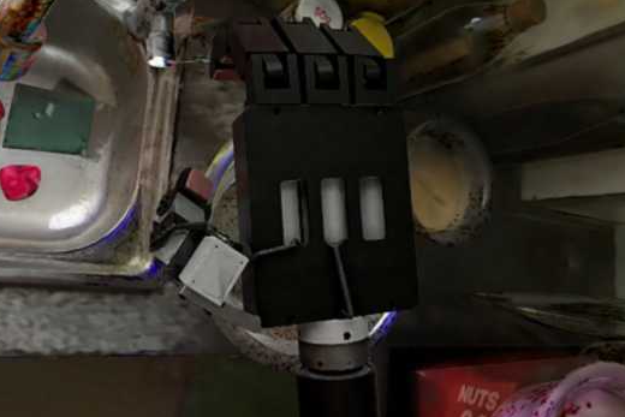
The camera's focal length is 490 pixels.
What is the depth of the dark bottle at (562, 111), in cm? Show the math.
Actual size ≈ 5.4 cm
Edges: (559, 97), (570, 138)
Size in the image = sqrt((570 - 559)^2 + (138 - 97)^2) = 42 px
Distance from the camera = focal length * actual size / size in the image = 490 * 5.4 / 42 = 63.0 cm
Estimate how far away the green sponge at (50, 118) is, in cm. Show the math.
Actual size ≈ 8.3 cm
Edges: (43, 151), (56, 91)
Size in the image = sqrt((56 - 43)^2 + (151 - 91)^2) = 61 px
Distance from the camera = focal length * actual size / size in the image = 490 * 8.3 / 61 = 66.7 cm
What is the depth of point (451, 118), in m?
0.691
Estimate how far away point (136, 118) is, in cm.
59.6
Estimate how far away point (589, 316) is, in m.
0.694
